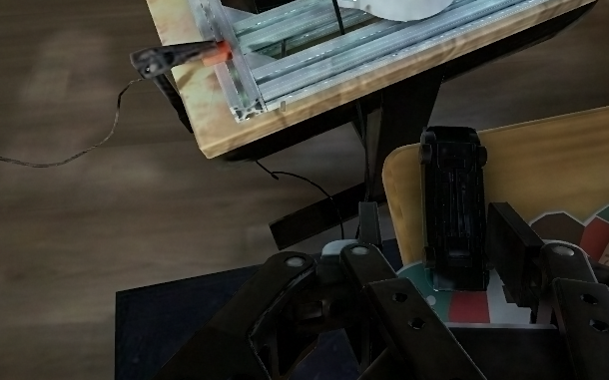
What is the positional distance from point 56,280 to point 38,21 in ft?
3.033

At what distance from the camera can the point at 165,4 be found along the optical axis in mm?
585

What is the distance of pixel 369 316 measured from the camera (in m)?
0.097

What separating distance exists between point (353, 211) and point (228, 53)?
668mm

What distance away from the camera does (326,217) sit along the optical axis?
3.568 ft

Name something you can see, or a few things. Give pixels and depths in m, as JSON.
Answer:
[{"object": "black toy car", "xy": [466, 221], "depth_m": 0.169}]

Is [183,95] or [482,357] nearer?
[482,357]

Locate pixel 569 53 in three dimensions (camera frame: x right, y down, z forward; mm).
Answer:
(822, -424, 1252)

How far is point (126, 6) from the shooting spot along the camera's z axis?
4.945 ft

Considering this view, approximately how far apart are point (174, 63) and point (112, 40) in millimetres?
1157

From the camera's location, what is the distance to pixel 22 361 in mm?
1137

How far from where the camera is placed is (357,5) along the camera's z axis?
1.611ft

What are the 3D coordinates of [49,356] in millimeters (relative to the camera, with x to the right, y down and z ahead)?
(-632, 413, 1133)

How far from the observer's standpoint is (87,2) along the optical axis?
1532 mm

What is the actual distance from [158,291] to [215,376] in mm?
713

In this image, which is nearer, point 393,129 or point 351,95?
point 351,95

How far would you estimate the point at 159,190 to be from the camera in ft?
4.112

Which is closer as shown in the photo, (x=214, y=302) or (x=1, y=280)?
(x=214, y=302)
